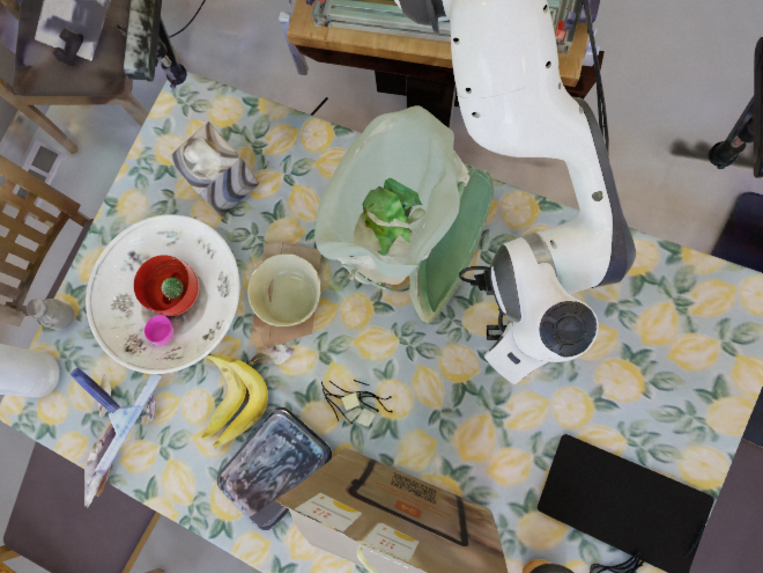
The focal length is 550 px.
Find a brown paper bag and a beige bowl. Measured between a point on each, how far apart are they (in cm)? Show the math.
Brown paper bag: at (394, 540), depth ≈ 72.5 cm
Beige bowl: at (304, 279), depth ≈ 114.0 cm
Difference in the image plane ≈ 40.1 cm
Depth difference = 114.0 - 72.5 = 41.5 cm
Straight-line distance = sqrt(difference in the image plane^2 + depth difference^2) = sqrt(40.1^2 + 41.5^2) = 57.7 cm
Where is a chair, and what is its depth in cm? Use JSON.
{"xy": [43, 68], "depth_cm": 172.9}
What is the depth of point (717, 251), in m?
1.711
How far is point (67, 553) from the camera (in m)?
1.460
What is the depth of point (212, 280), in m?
1.171
